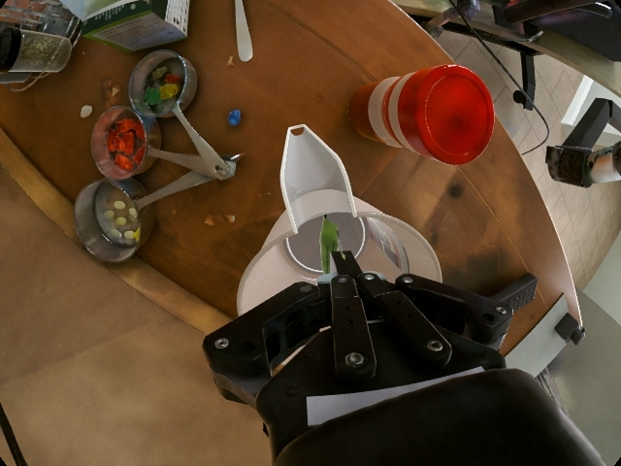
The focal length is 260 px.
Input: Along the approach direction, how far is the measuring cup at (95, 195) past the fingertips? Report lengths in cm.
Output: 8.7
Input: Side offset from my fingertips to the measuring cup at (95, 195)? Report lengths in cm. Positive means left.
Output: +25.8
